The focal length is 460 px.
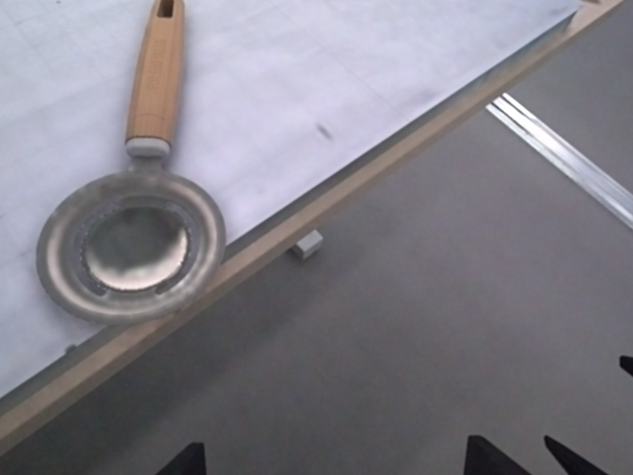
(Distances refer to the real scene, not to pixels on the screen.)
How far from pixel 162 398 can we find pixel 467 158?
31.83 inches

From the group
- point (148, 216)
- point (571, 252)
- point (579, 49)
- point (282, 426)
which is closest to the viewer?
point (148, 216)

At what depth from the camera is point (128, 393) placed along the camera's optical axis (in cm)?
75.9

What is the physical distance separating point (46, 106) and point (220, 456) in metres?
0.642

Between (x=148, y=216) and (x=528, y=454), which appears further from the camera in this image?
(x=528, y=454)

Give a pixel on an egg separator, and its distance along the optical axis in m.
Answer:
(129, 278), 0.192 m

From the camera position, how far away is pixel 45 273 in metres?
0.177

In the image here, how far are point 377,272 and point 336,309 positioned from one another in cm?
11.6

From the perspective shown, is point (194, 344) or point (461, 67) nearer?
point (461, 67)

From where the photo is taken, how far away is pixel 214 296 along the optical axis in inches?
9.03

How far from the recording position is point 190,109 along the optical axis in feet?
0.800

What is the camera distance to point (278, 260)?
897 millimetres

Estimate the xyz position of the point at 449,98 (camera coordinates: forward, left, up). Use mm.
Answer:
(279, -81, 85)

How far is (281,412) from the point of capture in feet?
2.529

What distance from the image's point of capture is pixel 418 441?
773mm

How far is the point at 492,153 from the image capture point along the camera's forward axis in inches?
42.69

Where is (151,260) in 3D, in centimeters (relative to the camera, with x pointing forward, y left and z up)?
(20.0, 7.1, -1.0)

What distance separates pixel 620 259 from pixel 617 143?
34.2 cm
